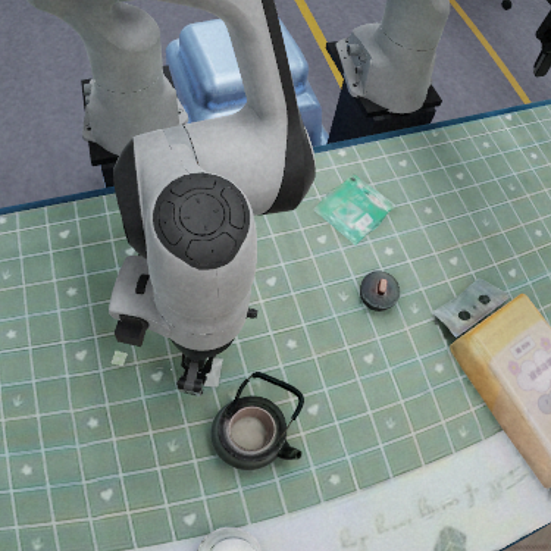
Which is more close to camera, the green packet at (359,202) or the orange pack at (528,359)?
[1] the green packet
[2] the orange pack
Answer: 2
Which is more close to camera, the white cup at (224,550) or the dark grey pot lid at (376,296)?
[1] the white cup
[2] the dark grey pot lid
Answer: 1
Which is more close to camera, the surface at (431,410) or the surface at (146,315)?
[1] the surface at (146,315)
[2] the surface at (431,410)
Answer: 1
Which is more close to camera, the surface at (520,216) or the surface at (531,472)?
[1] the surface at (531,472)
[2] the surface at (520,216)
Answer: 1
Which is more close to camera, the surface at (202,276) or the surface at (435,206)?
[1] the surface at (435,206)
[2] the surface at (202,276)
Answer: 2
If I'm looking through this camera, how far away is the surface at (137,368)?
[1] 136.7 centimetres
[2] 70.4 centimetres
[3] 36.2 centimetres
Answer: 2
